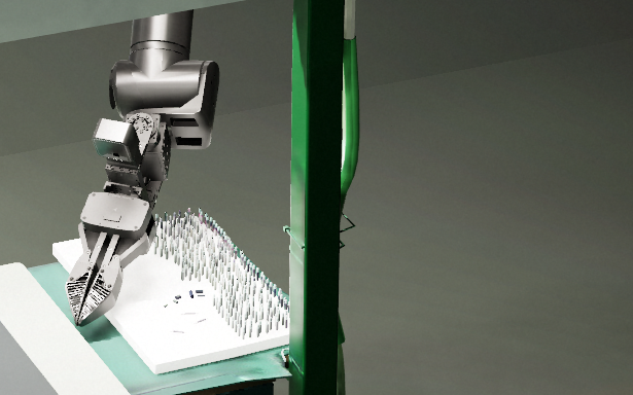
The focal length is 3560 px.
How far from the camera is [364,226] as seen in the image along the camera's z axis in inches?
239.02

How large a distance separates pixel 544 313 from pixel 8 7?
2.11 metres

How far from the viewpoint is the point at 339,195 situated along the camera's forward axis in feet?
13.52

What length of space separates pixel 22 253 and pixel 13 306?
5.562ft

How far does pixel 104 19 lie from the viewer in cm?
393.1

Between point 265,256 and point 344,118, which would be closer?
point 344,118

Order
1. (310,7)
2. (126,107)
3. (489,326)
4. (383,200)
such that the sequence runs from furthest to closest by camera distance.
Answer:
(383,200) > (489,326) > (126,107) > (310,7)

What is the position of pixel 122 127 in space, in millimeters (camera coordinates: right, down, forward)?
(-231, -84, 4253)

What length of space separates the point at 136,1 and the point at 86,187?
2257mm

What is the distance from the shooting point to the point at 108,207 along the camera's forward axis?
4.31 m

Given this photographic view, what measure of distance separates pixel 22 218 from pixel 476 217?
2.545 feet

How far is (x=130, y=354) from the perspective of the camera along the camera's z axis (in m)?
4.24

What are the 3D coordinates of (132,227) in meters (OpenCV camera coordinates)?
(-0.222, 0.037, 4.292)

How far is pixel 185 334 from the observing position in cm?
425.7

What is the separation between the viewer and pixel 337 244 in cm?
415.2

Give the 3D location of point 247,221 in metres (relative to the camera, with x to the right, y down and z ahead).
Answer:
(-0.118, 0.041, 6.079)

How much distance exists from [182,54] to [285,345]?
41.1cm

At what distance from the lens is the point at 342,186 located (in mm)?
4150

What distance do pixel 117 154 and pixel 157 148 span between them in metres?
0.08

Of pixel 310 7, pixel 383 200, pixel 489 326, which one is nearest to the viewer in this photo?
pixel 310 7

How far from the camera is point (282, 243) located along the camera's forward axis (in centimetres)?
601.3

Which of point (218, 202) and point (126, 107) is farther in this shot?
point (218, 202)

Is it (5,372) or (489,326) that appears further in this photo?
(489,326)
